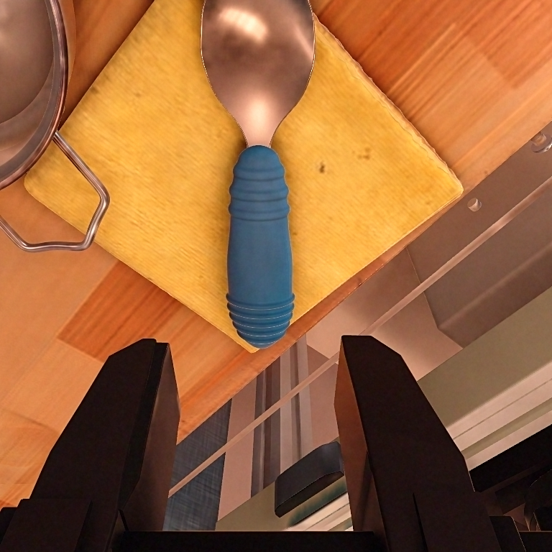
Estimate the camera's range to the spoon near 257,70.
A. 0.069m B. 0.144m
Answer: B
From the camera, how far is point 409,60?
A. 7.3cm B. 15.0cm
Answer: B
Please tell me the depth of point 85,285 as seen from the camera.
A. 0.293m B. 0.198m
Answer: B
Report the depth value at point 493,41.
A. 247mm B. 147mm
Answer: B
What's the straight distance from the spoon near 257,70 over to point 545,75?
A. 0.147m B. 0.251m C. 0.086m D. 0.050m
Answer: C
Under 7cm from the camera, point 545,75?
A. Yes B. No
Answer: B
